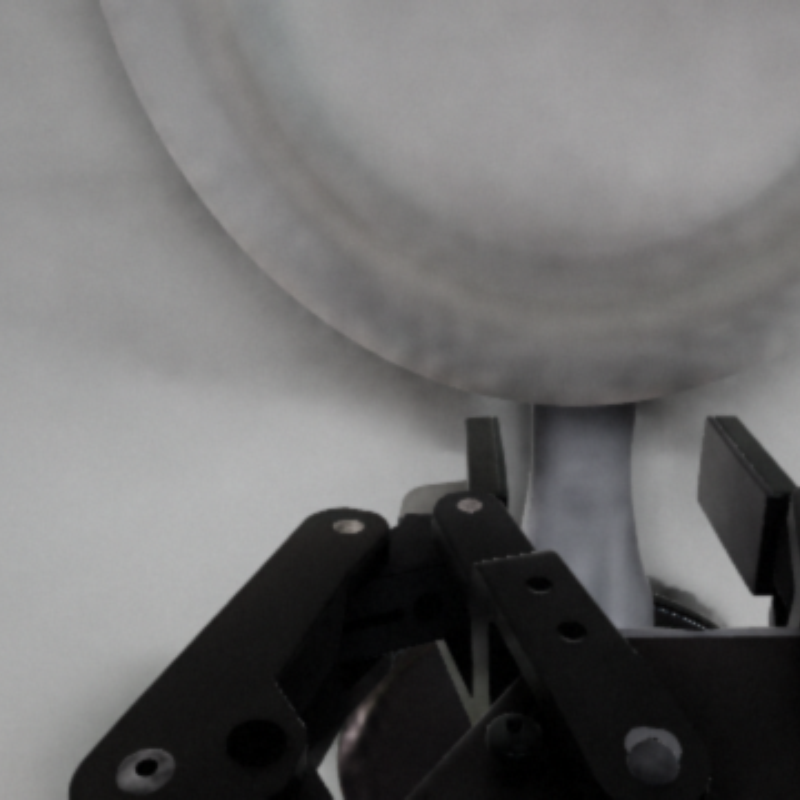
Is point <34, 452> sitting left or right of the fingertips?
left
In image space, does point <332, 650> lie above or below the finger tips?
below
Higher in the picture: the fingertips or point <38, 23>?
point <38, 23>
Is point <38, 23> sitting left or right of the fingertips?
left
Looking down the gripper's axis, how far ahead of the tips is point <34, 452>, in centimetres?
about 1.0 cm
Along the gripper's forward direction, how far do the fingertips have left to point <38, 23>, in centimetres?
about 1.3 cm
